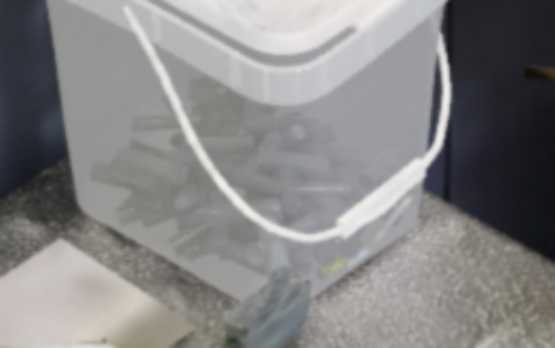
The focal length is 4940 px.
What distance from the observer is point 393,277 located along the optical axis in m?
3.211

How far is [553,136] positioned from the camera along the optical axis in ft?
12.428

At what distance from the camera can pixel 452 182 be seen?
3.705 metres

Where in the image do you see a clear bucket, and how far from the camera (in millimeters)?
(163,104), 3125 millimeters

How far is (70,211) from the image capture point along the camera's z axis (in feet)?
10.712

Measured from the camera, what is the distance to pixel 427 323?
3.175m
